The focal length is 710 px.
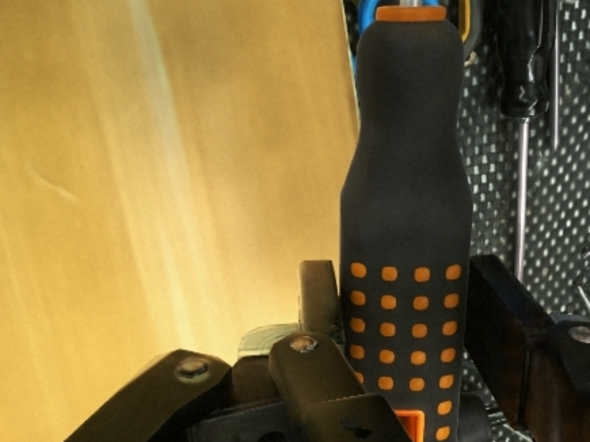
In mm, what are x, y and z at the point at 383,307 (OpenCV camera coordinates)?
(18, 18, 144)

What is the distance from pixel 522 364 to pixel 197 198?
0.12m

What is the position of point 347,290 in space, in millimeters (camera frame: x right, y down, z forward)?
(11, 14, 147)

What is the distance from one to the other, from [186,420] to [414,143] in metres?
0.07

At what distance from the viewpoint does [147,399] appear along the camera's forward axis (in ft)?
0.34

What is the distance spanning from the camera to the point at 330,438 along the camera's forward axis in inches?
3.42

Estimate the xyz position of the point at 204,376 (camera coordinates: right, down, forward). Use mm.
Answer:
(-14, 24, 109)

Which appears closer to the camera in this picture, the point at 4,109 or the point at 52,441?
the point at 4,109

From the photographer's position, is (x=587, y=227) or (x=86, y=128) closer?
(x=86, y=128)

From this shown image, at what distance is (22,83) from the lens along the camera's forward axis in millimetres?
201

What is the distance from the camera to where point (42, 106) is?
0.667 ft

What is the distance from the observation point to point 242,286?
0.727 feet

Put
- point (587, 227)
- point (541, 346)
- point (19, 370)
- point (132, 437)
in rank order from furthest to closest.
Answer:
point (587, 227), point (19, 370), point (541, 346), point (132, 437)

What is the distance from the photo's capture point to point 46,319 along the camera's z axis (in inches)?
8.78

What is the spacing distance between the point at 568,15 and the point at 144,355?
0.774 feet

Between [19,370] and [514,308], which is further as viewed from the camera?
[19,370]

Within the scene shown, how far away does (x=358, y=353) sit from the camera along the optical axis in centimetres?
14.9

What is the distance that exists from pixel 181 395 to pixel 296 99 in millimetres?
119

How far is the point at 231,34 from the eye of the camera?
199 millimetres

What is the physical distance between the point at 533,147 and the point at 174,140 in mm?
197

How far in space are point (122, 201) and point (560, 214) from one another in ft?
0.74

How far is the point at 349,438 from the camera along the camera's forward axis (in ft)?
0.28

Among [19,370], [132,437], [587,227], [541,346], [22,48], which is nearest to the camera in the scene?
[132,437]
